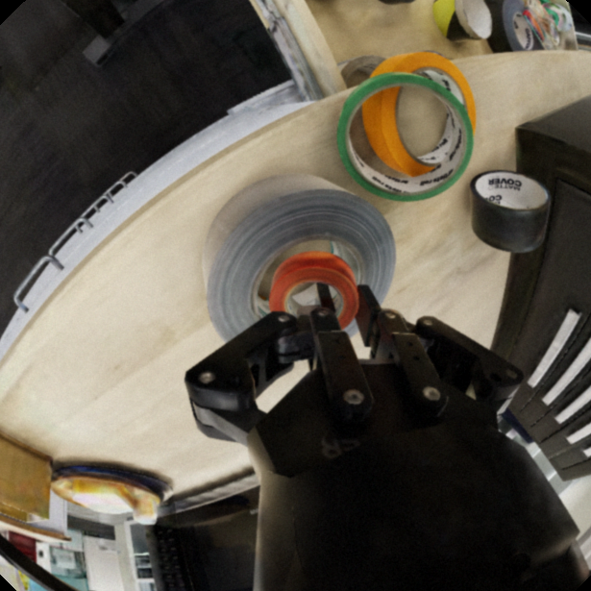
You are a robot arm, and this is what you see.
what is distance of the green tape at column 403, row 187 to the camera
Report lengths in inches. Format: JSON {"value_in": 7.1}
How far does the red tape at column 323, row 271 sit from pixel column 330, row 248? Report lengths in inches. Format: JSON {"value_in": 3.5}
Along the viewing direction, how far away is the plate at column 61, row 487? Report lengths in inches. Format: JSON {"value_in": 11.5}
Is the red tape at column 323, row 271 or is pixel column 330, row 248 the farther one from the camera? Format: JSON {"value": "pixel column 330, row 248"}
Distance of the black tape roll at column 523, row 217 from the lens? Report lengths in inches. Format: JSON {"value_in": 7.1}
Which one is more distant from the lens: pixel column 122, row 397 or pixel column 220, row 222? Format: JSON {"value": "pixel column 122, row 397"}
In terms of distance from the camera, does pixel column 174, row 258 exceed pixel column 475, row 383? Format: JSON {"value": true}
